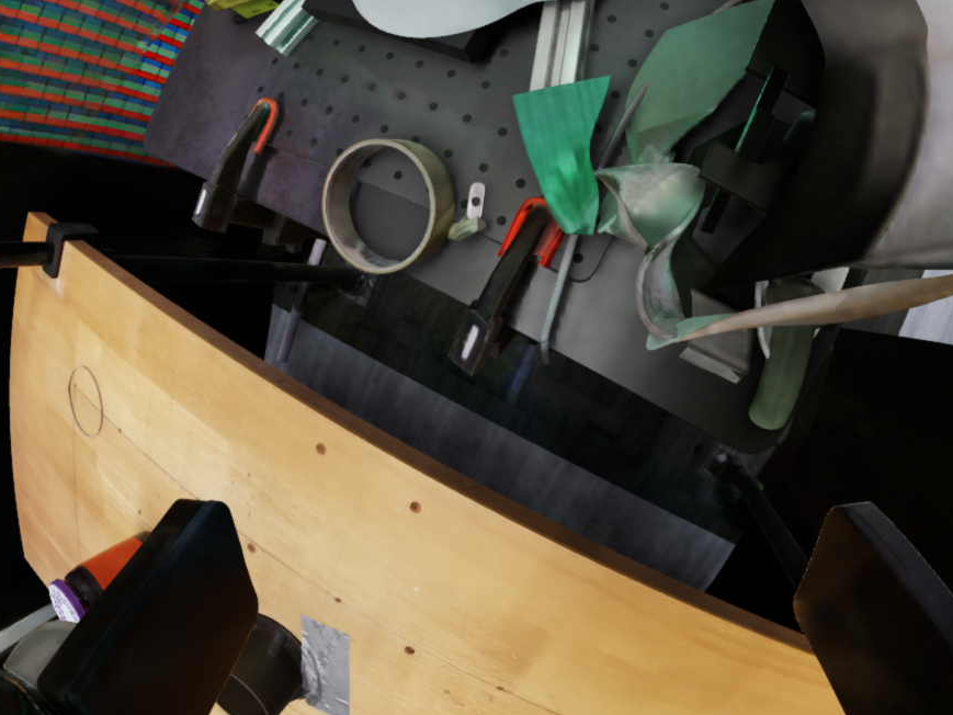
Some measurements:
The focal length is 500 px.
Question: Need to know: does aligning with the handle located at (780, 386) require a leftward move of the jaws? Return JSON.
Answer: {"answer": false}

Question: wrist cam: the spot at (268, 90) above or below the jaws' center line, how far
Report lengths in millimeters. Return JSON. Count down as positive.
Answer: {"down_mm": -145}

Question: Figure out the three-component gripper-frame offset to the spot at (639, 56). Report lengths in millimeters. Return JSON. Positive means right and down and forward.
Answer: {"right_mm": 72, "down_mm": -139, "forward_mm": 242}

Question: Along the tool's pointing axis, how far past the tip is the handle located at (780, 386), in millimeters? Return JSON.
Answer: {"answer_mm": 172}

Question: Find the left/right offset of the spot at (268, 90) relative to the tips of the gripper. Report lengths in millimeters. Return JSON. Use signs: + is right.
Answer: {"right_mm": -191}

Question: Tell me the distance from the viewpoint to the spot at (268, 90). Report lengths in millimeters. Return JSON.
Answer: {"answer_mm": 293}

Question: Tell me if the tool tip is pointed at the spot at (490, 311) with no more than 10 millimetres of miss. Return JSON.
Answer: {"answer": false}

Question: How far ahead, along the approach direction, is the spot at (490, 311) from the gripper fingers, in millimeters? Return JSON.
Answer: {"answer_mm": 194}

